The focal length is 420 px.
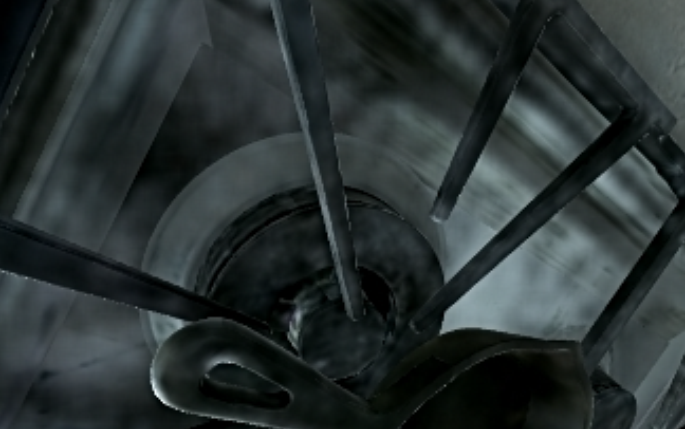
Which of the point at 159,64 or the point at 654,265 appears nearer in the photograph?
the point at 159,64

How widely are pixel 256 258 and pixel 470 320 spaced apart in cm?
16.2

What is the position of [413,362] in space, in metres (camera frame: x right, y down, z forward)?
(0.021, 0.045, 0.123)

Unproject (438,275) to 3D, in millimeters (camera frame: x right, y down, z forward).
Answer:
(45, 30, 197)

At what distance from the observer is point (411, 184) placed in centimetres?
22.1

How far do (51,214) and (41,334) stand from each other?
5.5 centimetres

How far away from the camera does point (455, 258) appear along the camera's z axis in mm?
247

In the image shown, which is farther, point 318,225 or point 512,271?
point 512,271

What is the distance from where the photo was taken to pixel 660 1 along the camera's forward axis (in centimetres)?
21.0

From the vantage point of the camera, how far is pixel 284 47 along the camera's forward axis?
11.6cm

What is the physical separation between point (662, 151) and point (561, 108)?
4.8 centimetres

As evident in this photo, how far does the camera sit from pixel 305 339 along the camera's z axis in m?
0.169

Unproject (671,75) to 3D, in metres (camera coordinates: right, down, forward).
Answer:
(0.174, -0.073, 0.226)

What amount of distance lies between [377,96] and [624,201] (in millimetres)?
153

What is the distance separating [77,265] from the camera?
11.0cm

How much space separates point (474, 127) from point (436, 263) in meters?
0.074

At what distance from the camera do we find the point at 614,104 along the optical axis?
0.573ft

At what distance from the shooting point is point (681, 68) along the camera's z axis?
227 millimetres

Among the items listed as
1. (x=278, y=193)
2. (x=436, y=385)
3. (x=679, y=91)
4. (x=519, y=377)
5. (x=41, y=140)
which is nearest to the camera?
(x=436, y=385)

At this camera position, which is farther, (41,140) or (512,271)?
(512,271)

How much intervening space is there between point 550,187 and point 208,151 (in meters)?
0.141

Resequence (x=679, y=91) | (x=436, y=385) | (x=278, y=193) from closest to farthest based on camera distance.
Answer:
(x=436, y=385)
(x=278, y=193)
(x=679, y=91)

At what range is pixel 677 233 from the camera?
19.3 cm
